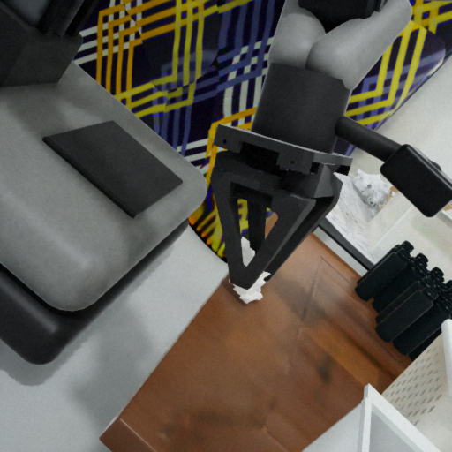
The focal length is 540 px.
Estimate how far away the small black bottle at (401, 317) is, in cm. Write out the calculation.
Physical size ≈ 6.5 cm
Endpoints: (380, 337), (434, 289)
Size in the image = √((434 - 380)² + (337 - 289)²) = 72 px
Distance from the camera = focal length · physical size / size in the image = 540 · 6.5 / 72 = 48.8 cm
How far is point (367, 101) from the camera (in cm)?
105.0
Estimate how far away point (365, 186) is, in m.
0.86
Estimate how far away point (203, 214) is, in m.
1.21
